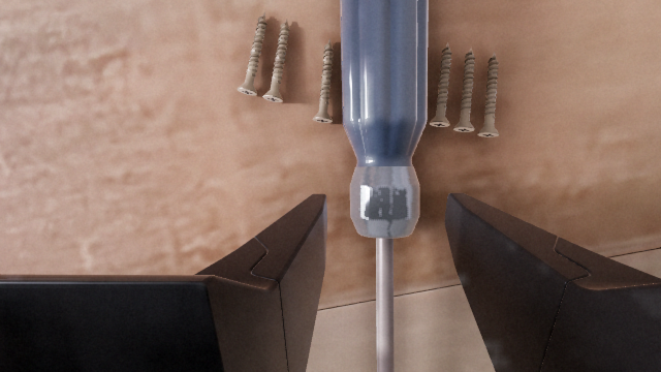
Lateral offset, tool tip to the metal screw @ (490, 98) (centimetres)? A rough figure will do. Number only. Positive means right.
4

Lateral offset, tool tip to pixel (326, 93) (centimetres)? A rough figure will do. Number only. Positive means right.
-2

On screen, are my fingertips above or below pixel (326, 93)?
below

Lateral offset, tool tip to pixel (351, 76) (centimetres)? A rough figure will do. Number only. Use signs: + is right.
-1

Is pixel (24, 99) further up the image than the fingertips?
yes

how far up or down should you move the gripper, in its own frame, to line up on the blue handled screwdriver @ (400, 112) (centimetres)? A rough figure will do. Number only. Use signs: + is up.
3

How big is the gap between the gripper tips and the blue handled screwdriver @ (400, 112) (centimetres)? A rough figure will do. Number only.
3

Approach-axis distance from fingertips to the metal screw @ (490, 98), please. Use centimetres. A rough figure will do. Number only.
4

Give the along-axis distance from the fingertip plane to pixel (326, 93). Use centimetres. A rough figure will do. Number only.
4

